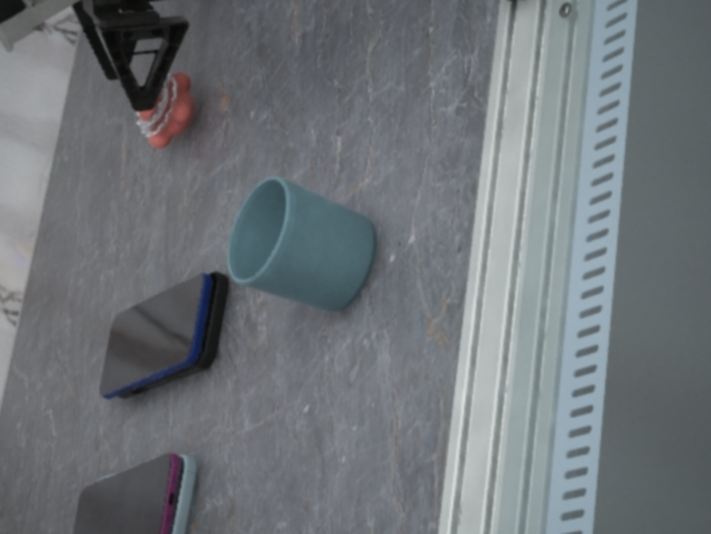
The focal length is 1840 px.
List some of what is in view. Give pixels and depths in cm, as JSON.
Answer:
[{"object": "black phone case", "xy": [220, 285], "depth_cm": 133.6}, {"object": "blue cup", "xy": [285, 260], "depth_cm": 114.4}]

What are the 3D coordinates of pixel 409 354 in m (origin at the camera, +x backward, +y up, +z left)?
(-1.107, -0.053, -0.033)

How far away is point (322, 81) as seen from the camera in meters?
1.323

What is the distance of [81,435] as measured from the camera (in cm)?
148.6

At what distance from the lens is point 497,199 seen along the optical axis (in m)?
1.077

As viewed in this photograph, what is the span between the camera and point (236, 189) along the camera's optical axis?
1386 mm

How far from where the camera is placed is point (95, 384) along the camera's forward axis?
4.900 ft

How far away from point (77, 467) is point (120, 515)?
152 mm

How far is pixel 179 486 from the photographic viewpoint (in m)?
1.304

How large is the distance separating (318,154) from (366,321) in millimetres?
175

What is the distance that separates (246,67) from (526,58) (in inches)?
15.49

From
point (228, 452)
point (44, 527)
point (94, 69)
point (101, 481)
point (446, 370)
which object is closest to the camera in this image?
point (446, 370)

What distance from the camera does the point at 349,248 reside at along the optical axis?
116.4 centimetres

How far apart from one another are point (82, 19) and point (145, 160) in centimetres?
13.6

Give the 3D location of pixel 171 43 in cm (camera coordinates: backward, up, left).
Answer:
(-140.5, 17.1, 14.1)

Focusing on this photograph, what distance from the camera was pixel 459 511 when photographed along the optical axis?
1.020m

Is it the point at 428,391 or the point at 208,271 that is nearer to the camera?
the point at 428,391

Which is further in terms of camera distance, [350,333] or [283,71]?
[283,71]
